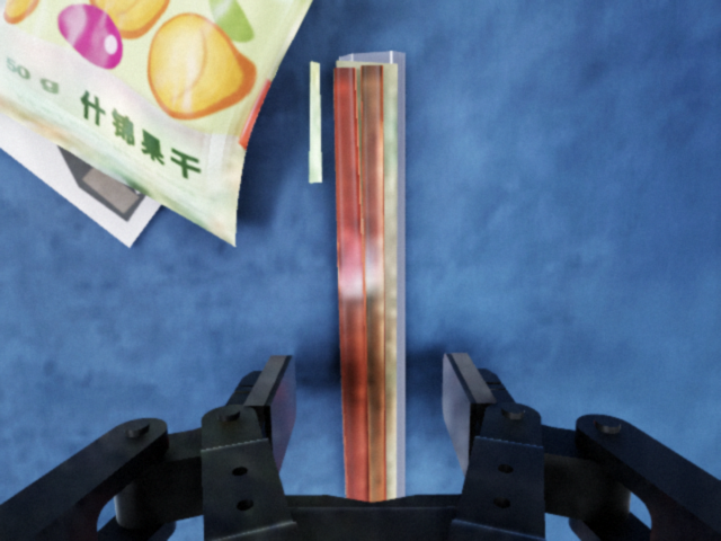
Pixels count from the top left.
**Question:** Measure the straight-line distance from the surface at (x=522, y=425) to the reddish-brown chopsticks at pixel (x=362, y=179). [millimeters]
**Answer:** 83 millimeters.

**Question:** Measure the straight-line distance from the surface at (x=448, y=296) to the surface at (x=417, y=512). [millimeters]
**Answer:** 89 millimeters.

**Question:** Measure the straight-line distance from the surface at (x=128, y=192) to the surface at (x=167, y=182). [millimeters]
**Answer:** 21 millimeters.

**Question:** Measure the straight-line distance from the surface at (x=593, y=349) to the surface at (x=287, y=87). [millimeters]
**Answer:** 130 millimeters.

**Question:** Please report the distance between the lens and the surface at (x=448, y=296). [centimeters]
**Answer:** 16.2 centimeters.

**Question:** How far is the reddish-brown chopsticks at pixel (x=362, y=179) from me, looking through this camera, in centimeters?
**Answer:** 15.0 centimeters.

